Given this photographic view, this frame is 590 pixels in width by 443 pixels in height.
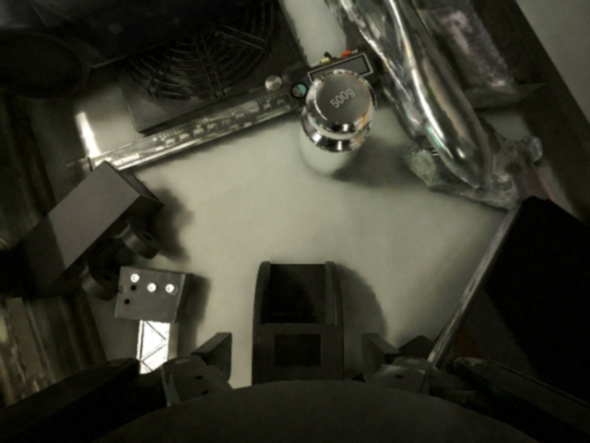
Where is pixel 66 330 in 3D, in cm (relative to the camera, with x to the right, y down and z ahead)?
(-13.4, 6.4, 16.6)

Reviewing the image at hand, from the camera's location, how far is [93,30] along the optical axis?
16.5 cm

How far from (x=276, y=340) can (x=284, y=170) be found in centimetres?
11.1

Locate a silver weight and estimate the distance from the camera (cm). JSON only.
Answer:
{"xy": [348, 102], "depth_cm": 13.4}

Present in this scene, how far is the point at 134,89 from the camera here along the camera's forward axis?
0.195 meters

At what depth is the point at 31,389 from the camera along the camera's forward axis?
0.130m

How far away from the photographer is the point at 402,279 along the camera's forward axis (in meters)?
0.185

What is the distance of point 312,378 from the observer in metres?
0.134

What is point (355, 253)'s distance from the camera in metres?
0.187

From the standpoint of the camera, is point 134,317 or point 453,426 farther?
point 134,317

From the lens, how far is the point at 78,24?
0.520 ft

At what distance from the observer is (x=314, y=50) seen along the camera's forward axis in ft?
0.678

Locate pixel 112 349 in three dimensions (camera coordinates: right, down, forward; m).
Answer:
(-0.116, 0.081, 0.179)

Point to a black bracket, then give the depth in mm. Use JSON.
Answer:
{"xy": [105, 206], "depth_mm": 160}

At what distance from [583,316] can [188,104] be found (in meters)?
0.270

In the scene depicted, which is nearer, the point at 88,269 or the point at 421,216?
the point at 88,269

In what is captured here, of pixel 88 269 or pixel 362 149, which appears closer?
pixel 88 269

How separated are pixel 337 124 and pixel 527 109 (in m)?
0.164

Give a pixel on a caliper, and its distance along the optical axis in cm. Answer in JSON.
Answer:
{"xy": [370, 69], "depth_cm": 18.4}

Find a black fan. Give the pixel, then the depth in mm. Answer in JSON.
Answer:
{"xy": [230, 60], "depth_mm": 200}

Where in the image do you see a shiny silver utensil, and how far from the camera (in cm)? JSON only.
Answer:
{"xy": [445, 121], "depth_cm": 15.8}

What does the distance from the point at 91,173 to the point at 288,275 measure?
0.427ft
